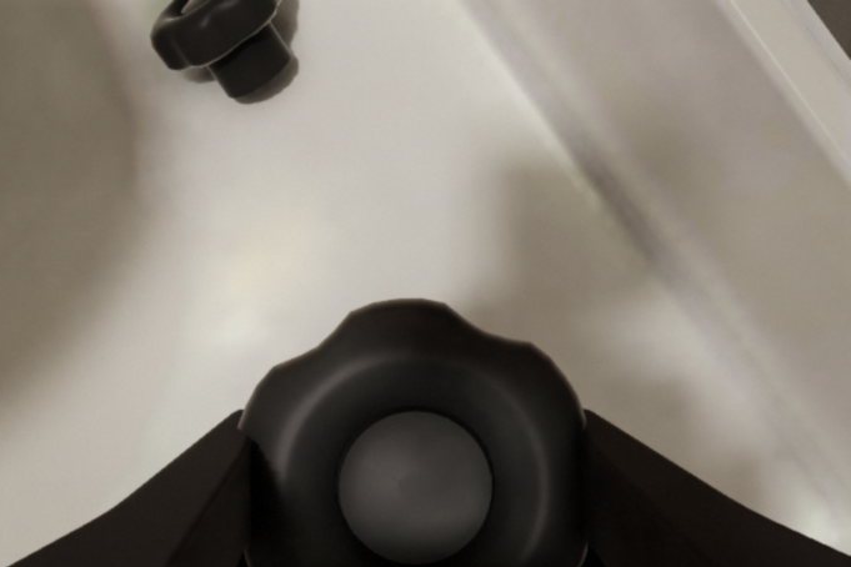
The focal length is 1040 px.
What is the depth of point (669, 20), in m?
0.208
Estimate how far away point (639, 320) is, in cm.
27.2
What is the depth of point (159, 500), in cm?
7.9
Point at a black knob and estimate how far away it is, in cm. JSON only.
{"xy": [249, 53], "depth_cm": 25.5}
